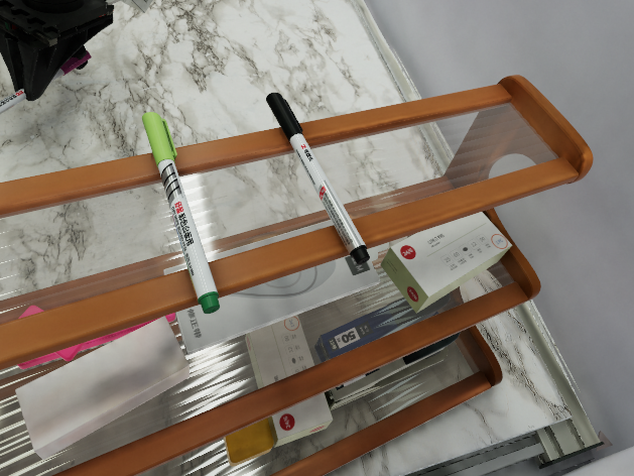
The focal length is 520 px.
**Estimate depth: pixel 364,379. [centimetres] Reply in plain English.**
From the viewpoint of this photo, pixel 364,379 is 52.9 cm away.

**Estimate depth: the pale green box located at 437,269. [centimetres] Reply in plain English.**
From the viewpoint of this photo, the pale green box located at 437,269 is 45.3 cm away.

**Estimate depth: the white pen located at 307,162. [centimetres] Reply in plain English.**
From the viewpoint of this photo, the white pen located at 307,162 is 33.8 cm away.

**Estimate depth: pixel 359,17. [centimetres] Reply in plain English.**
From the viewpoint of this photo, pixel 359,17 is 94.9 cm away.

**Estimate depth: pixel 72,27. [centimetres] Reply in plain English.**
From the viewpoint of this photo, pixel 72,27 is 49.3 cm away.

**Estimate depth: pixel 21,78. [centimetres] Reply in plain English.**
From the viewpoint of this photo, pixel 21,78 is 53.5 cm away.

